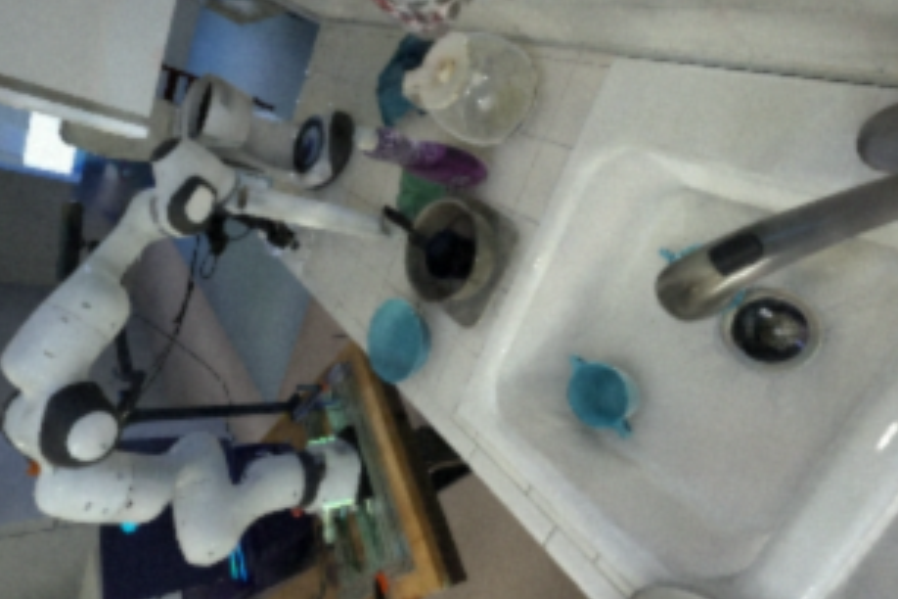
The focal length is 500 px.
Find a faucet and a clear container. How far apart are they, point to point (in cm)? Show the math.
Faucet: at (708, 268), depth ≈ 35.2 cm
Clear container: at (479, 77), depth ≈ 66.0 cm
Difference across the image ≈ 28.5 cm
Depth difference = 66.0 - 35.2 = 30.8 cm
Distance = √(difference across the image² + depth difference²) = √(28.5² + 30.8²) = 42.0 cm
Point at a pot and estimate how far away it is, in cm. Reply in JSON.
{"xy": [415, 265], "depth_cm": 83.1}
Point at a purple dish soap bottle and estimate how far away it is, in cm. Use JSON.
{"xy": [382, 139], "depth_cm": 67.0}
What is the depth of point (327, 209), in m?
0.902
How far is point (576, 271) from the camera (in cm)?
74.9
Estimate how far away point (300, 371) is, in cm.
299.9
